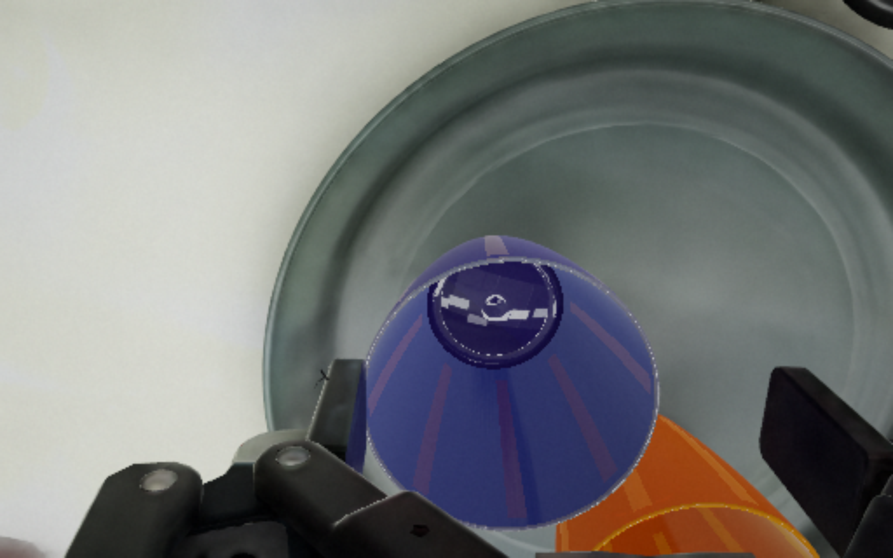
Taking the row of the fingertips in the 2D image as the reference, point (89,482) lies below it.
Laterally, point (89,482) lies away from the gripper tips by 7 inches to the left.
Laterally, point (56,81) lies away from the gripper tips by 6 inches to the left.
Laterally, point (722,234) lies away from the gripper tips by 3 inches to the right.
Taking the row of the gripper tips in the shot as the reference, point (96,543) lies below it.
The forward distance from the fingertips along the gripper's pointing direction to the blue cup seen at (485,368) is 4 inches.
